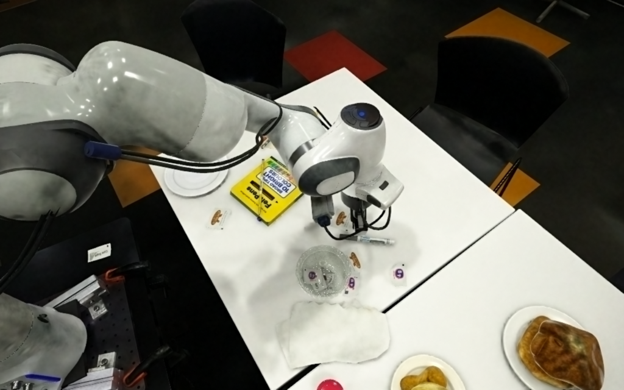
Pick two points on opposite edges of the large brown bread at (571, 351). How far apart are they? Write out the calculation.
Actual size ≈ 10.8 cm
Edge pixels: (560, 380), (581, 329)
Size in the image = √((581 - 560)² + (380 - 329)²) = 55 px
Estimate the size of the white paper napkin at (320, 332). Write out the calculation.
Actual size ≈ 24.4 cm
Edge pixels: (277, 336), (388, 327)
Size in the image = √((388 - 277)² + (336 - 327)²) = 111 px
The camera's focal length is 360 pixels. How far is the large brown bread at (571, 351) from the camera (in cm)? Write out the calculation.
Distance from the camera = focal length · actual size / size in the image = 360 · 10.8 / 55 = 70.7 cm
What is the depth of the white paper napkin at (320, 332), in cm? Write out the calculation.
Distance from the camera = focal length · actual size / size in the image = 360 · 24.4 / 111 = 79.1 cm
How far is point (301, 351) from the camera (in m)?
0.767
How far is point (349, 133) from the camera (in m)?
0.569
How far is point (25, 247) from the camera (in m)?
0.341
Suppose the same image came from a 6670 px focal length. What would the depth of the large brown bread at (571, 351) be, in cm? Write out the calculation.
Distance from the camera = focal length · actual size / size in the image = 6670 · 10.8 / 55 = 1309.7 cm
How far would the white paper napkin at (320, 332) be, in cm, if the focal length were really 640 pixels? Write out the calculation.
Distance from the camera = focal length · actual size / size in the image = 640 · 24.4 / 111 = 140.7 cm
